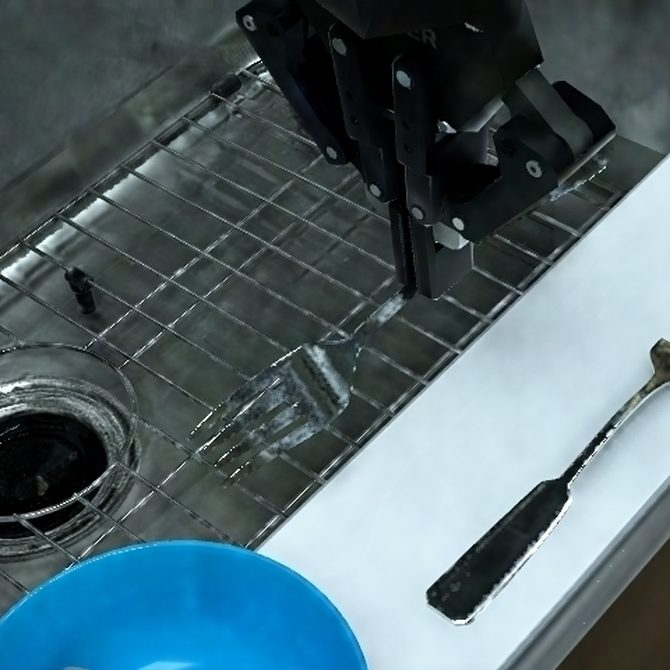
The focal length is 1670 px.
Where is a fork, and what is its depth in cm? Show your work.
Location: (316, 383)
Endpoints: (294, 350), (338, 415)
Size in pixels = sqrt((338 - 294)^2 + (415 - 350)^2) = 78 px
Actual size ≈ 2.5 cm
Distance from the camera = focal length * actual size / size in pixels = 1670 * 2.5 / 78 = 53.5 cm
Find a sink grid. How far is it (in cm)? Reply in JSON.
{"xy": [83, 278], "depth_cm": 93.0}
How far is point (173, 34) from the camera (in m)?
1.02
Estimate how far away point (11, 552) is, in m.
0.85
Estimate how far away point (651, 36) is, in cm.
89.2
